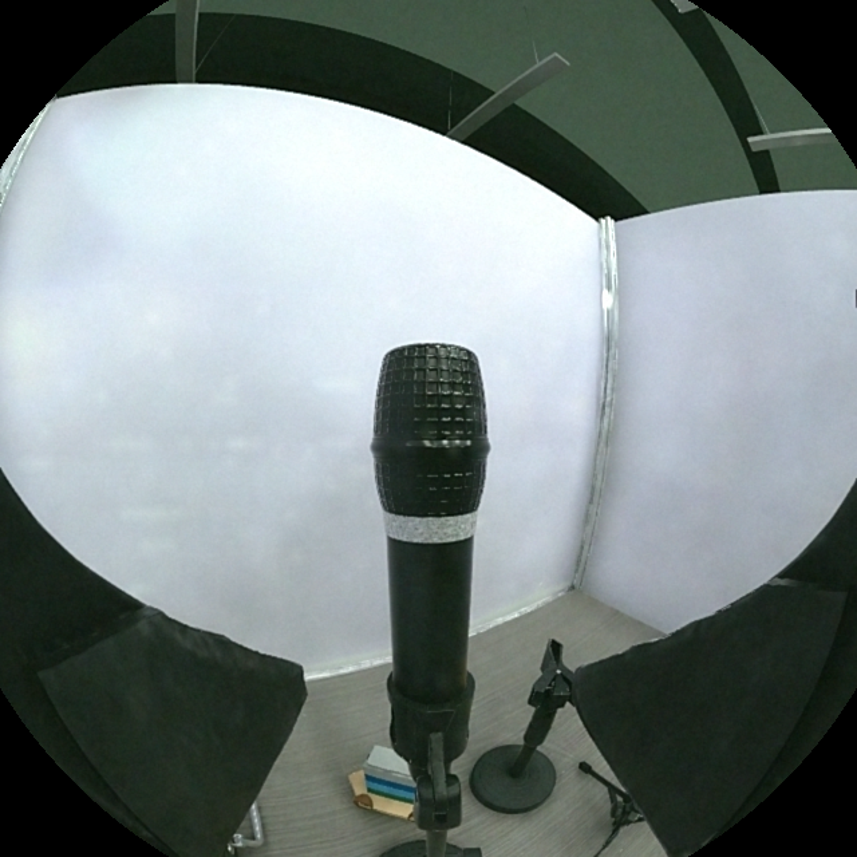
In the gripper's frame, the black microphone at (442, 494) sits relative to its pointing line, up or down, at 36 mm up.
You point straight at the tall black microphone stand at (415, 745) after moving 8 mm to the left and 81 mm down.
Distance from the claw tips to the short black microphone stand at (509, 767) is estimated at 424 mm.
